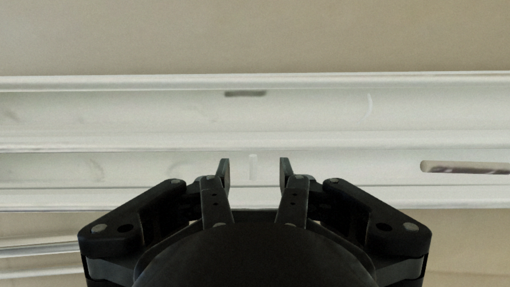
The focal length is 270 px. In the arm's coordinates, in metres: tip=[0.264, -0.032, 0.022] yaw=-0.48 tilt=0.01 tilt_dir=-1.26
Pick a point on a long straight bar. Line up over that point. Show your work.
Long straight bar: pixel (49, 237)
Spot straight below the gripper: (254, 168)
Offset right in the picture ≈ -0.191 m
Offset up in the picture ≈ -0.081 m
Picture right, in the arm's axes = (cos(yaw), sin(yaw)) = (cos(-0.48), sin(-0.48)) = (0.887, -0.462)
Picture up, in the arm's axes = (-sin(yaw), cos(yaw)) = (0.462, 0.887)
Move = offset right × picture right + offset up × picture up = -0.191 × (0.887, -0.462) + (-0.081) × (0.462, 0.887) = (-0.207, 0.016) m
Goal = tip + move = (0.264, -0.032) + (-0.207, 0.016) = (0.057, -0.016) m
Length of the move = √((-0.207)² + 0.016²) = 0.208 m
Lined up to begin with (within 0.02 m)? 0.208 ≥ 0.02, so no
